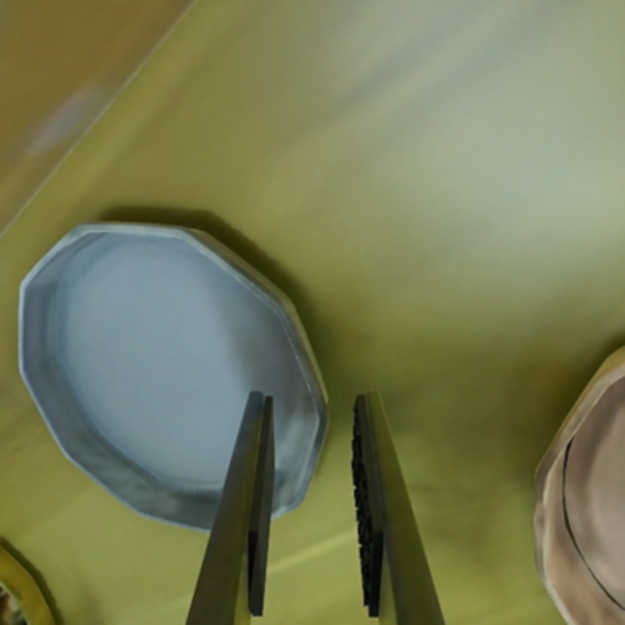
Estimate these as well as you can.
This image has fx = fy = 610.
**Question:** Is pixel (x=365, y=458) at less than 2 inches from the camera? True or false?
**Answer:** false

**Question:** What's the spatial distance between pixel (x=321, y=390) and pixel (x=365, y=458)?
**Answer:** 1.4 inches

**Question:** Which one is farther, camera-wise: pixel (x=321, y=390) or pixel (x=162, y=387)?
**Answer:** pixel (x=162, y=387)

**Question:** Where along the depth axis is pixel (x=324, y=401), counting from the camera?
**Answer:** 6.8 inches

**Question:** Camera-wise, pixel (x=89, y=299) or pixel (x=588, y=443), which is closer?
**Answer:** pixel (x=588, y=443)

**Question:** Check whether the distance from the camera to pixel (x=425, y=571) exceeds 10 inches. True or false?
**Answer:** false

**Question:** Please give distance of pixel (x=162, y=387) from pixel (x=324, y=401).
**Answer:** 2.5 inches

